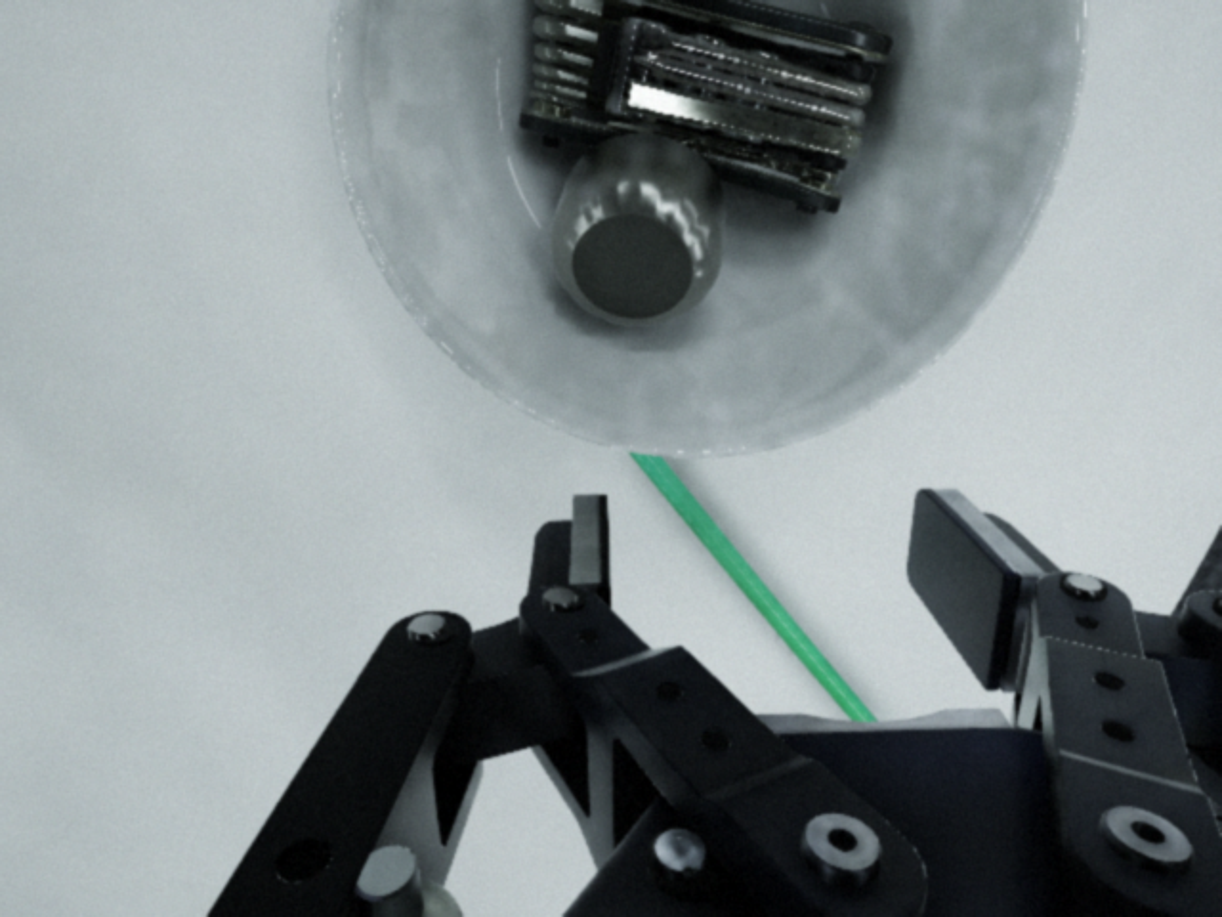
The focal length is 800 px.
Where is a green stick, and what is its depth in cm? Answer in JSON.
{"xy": [676, 490], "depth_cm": 27.1}
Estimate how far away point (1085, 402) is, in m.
0.270
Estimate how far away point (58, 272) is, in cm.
24.8
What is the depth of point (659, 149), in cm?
19.6
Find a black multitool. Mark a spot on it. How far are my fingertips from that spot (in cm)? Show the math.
Where the fingertips would meet: at (751, 528), depth ≈ 16.9 cm
Black multitool: at (715, 83), depth ≈ 19.0 cm
Ahead = object depth − fingertip depth = 19.0 − 16.9 = 2.1 cm
Right of the fingertips ≈ -0.5 cm
Down from the fingertips ≈ -10.4 cm
Total distance = √(ahead² + right² + down²) = √(2.1² + (-0.5)² + (-10.4)²) = 10.6 cm
